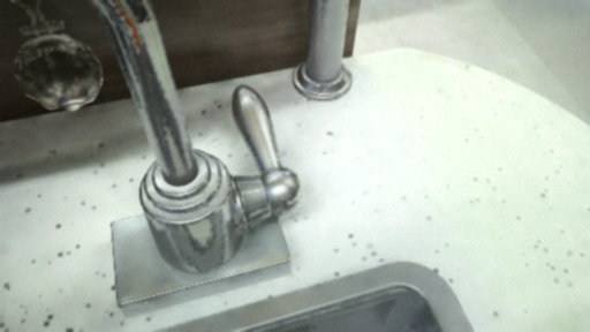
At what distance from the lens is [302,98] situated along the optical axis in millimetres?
343

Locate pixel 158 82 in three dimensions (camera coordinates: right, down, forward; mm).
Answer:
(-46, -28, 161)

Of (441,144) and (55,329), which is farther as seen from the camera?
(441,144)

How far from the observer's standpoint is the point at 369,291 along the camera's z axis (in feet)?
0.842

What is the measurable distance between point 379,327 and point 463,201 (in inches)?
3.70

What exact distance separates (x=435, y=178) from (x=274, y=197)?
121 millimetres

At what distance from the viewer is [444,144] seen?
1.051 feet

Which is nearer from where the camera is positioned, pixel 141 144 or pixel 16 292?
pixel 16 292

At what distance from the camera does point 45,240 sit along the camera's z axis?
273 mm

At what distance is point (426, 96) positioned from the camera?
347 mm

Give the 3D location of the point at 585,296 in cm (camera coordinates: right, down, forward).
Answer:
(15.9, 7.1, 26.0)

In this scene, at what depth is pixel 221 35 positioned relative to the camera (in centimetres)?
31.9

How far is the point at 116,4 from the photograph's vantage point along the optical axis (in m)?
0.135

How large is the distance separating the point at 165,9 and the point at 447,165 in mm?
204

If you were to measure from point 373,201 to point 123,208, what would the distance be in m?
0.152

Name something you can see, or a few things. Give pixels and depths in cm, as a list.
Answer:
- tap spout (149,62): 15.3 cm
- tap lever (286,196): 23.7 cm
- hanging utensil (61,84): 24.9 cm

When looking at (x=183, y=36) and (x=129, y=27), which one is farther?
(x=183, y=36)

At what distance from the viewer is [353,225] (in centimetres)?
28.3
